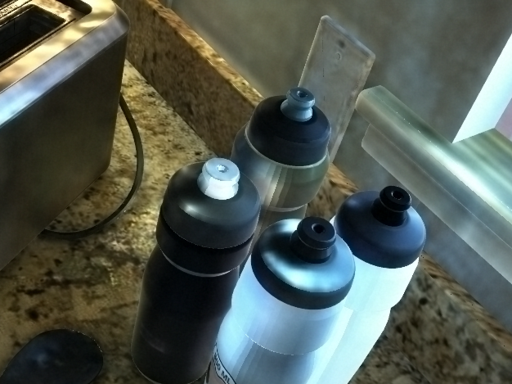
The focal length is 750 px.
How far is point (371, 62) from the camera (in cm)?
67.2
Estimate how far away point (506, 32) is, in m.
0.56
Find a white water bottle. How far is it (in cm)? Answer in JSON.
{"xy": [281, 318], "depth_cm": 47.9}
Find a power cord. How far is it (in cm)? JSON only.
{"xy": [140, 157], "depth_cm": 77.3}
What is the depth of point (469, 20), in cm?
58.5
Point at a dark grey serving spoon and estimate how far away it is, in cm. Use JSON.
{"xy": [33, 380], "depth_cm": 61.6}
